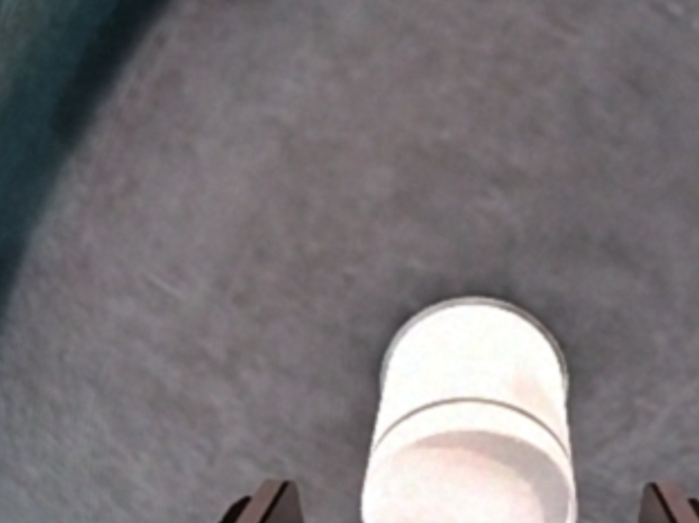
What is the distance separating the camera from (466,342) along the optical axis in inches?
6.05

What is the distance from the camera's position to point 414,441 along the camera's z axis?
0.112 meters

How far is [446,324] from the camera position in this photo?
0.173 m

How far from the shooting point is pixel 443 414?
0.379ft

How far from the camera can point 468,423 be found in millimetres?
109

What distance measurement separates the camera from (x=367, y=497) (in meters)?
0.117

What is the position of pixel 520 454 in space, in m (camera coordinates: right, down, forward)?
(0.038, 0.045, 0.110)

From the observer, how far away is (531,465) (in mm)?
110

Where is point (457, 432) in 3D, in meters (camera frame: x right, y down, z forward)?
(0.023, 0.039, 0.113)

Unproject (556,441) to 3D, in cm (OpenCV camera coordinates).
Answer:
(4.8, 4.4, 11.4)

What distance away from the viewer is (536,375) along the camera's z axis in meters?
0.141

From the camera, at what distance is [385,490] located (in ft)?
0.394
